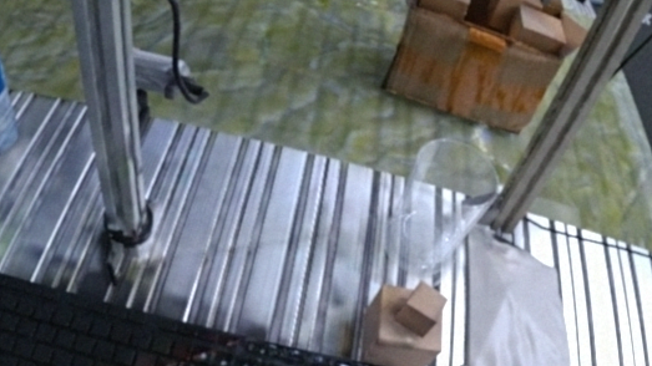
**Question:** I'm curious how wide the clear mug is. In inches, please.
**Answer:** 2.9 inches

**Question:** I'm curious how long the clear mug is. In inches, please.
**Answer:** 5.8 inches

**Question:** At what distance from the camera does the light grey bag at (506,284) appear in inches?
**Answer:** 22.7 inches

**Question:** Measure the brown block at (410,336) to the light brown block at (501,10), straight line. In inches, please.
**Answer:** 18.4 inches

